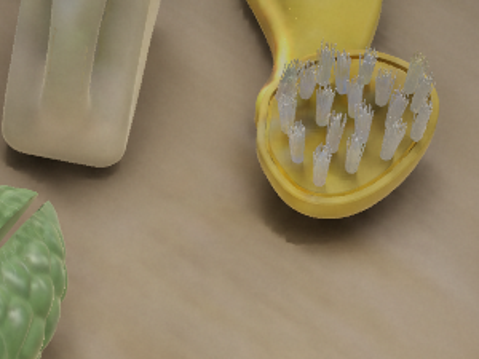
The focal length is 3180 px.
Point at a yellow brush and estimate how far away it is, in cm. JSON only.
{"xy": [334, 120], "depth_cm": 63.7}
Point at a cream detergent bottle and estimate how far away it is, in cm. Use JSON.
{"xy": [79, 58], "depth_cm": 63.1}
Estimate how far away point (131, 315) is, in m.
0.636
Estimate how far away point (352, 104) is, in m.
0.646
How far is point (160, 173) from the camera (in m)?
0.665
